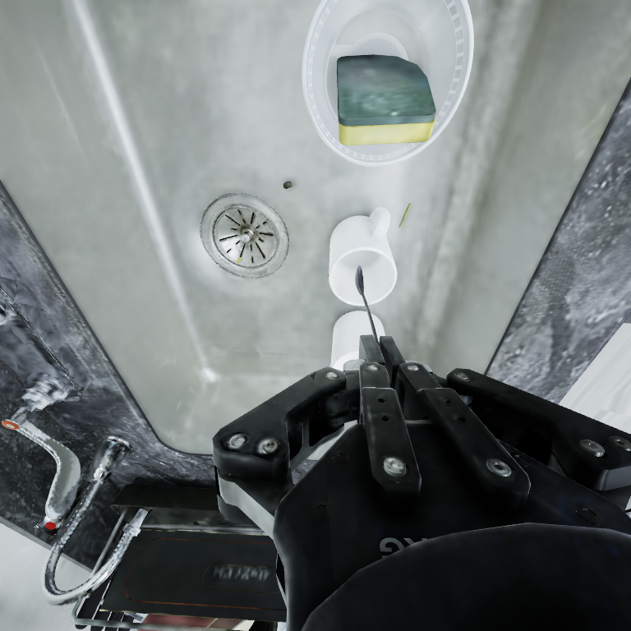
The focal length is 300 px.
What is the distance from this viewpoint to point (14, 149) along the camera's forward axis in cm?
21.4

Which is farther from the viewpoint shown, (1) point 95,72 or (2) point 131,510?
(2) point 131,510

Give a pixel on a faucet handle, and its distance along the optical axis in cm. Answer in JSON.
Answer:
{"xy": [62, 489], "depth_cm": 30.3}

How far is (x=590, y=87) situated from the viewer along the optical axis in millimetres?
178

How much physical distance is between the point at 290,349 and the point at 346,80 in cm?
35.3

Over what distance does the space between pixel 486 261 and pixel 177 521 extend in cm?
65.7

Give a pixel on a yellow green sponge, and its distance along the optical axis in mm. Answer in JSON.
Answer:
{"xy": [401, 88], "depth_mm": 229}

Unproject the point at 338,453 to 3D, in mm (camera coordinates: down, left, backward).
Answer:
(39, -7, -84)

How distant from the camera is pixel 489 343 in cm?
28.5

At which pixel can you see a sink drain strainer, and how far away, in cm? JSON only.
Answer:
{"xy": [252, 248], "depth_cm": 40.5}

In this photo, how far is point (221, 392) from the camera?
1.670ft

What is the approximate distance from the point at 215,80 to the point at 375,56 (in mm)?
146

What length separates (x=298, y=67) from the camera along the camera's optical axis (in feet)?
0.878

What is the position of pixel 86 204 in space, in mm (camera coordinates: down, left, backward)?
(-104, 213, -275)

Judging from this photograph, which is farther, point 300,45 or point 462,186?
point 462,186

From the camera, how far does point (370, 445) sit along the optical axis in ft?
0.257

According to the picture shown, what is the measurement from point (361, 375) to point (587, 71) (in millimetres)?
234

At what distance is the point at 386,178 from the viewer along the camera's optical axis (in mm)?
319

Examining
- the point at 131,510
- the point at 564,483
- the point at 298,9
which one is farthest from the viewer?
the point at 131,510

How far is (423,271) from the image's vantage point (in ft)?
1.251
